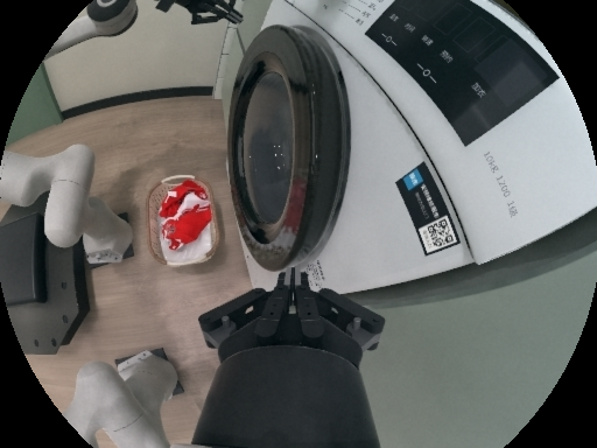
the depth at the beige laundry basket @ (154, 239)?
Around 21.9 inches
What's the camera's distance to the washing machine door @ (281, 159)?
Around 12.5 inches
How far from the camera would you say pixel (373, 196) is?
Around 7.2 inches
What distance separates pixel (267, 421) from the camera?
Around 1.6 inches
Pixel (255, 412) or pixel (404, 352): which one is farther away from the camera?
Pixel (404, 352)
